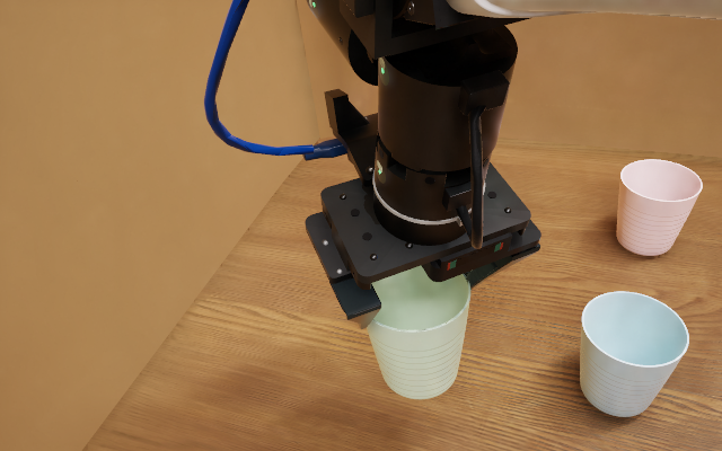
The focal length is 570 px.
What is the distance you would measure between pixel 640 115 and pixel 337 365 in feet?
1.696

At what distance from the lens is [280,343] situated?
0.570m

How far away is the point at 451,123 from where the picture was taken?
0.229 meters

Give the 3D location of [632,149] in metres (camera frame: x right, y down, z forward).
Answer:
(0.370, -0.104, 0.775)

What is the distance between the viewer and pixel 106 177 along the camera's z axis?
48.4 cm

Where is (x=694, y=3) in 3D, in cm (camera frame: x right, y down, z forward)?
(6.0, -4.0, 10.2)

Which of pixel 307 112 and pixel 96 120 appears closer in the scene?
pixel 96 120

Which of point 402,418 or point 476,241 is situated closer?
point 476,241

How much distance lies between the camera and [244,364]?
0.553 m

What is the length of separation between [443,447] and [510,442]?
5.4 cm

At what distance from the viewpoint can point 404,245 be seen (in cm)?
29.6

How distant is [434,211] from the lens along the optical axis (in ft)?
0.899

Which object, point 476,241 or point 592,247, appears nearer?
point 476,241

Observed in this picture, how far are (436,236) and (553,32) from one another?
20.96 inches

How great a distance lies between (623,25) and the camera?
0.682 m

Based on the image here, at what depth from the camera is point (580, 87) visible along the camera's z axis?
74.6 cm

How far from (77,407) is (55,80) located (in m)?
0.271
